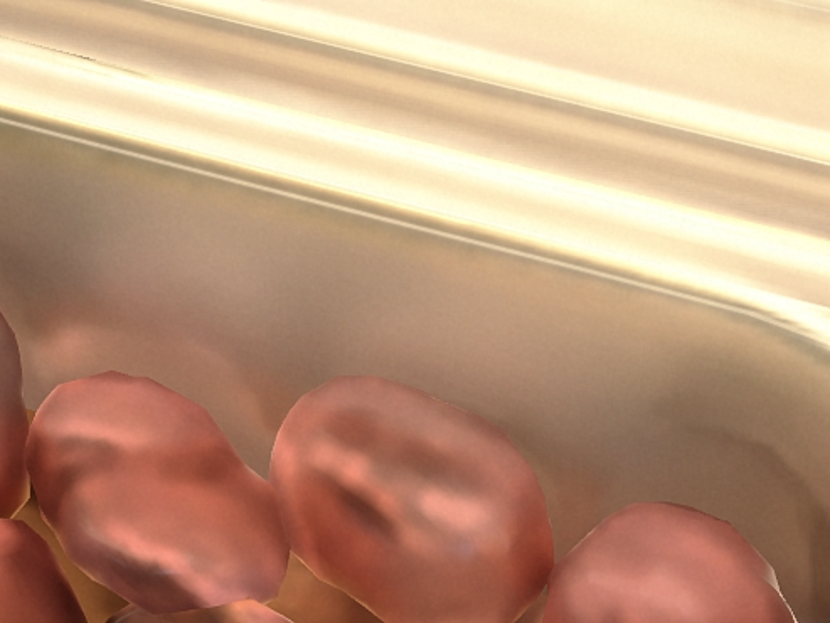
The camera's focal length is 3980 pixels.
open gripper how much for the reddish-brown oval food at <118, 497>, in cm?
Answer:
3.5 cm
